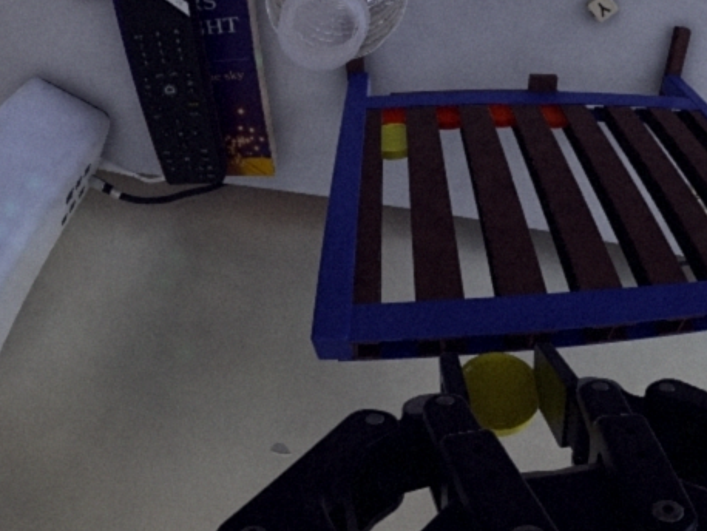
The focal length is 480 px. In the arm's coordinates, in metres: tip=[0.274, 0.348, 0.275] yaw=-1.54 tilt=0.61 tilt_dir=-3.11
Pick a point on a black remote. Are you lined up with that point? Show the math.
Black remote: at (167, 82)
Going straight down, the gripper lands at: (445, 96)
Gap right in the image ≈ -0.192 m
Gap up in the image ≈ 0.032 m
Image right, in the arm's axes = (cos(yaw), sin(yaw)) = (cos(-1.54), sin(-1.54)) = (0.031, -1.000)
Image up, in the arm's axes = (-sin(yaw), cos(yaw)) = (1.000, 0.031)
Move = gap right · image right + gap up · image up = -0.192 · (0.031, -1.000) + 0.032 · (1.000, 0.031) = (0.026, 0.193) m
Target = tip + move = (0.274, 0.348) + (0.026, 0.193) = (0.300, 0.541) m
Distance to move = √(0.026² + 0.193²) = 0.195 m
Lined up (within 0.02 m)? 0.195 ≥ 0.02, so no
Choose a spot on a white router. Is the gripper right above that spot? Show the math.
White router: at (22, 182)
Going straight down, the gripper lands at: (445, 96)
Gap right in the image ≈ -0.301 m
Gap up in the image ≈ 0.009 m (measured parallel to the ground, though from here the point appears below the landing spot)
Image right, in the arm's axes = (cos(yaw), sin(yaw)) = (cos(-1.54), sin(-1.54)) = (0.031, -1.000)
Image up, in the arm's axes = (-sin(yaw), cos(yaw)) = (1.000, 0.031)
Move = gap right · image right + gap up · image up = -0.301 · (0.031, -1.000) + 0.009 · (1.000, 0.031) = (0.000, 0.301) m
Target = tip + move = (0.274, 0.348) + (0.000, 0.301) = (0.274, 0.649) m
Distance to move = √(0.000² + 0.301²) = 0.301 m
Lined up (within 0.02 m)? 0.301 ≥ 0.02, so no
